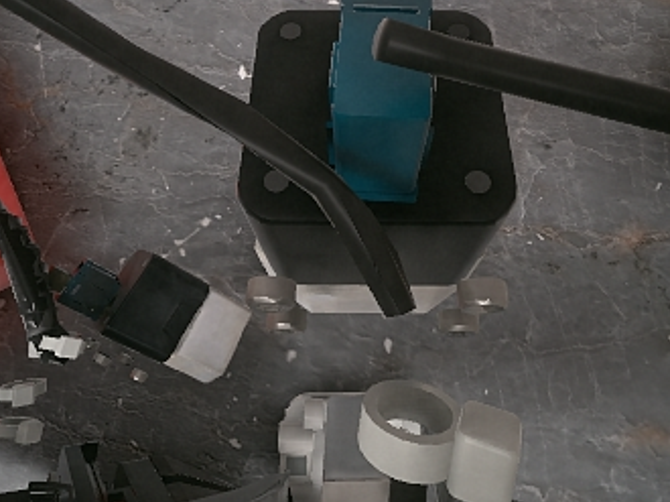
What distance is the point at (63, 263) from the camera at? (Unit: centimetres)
27.6
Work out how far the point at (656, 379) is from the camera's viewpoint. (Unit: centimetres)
26.5
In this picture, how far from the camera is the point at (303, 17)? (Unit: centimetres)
6.1
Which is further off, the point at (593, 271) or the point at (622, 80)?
point at (593, 271)
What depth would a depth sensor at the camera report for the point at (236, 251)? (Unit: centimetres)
27.6
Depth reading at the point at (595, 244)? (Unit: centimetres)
27.5
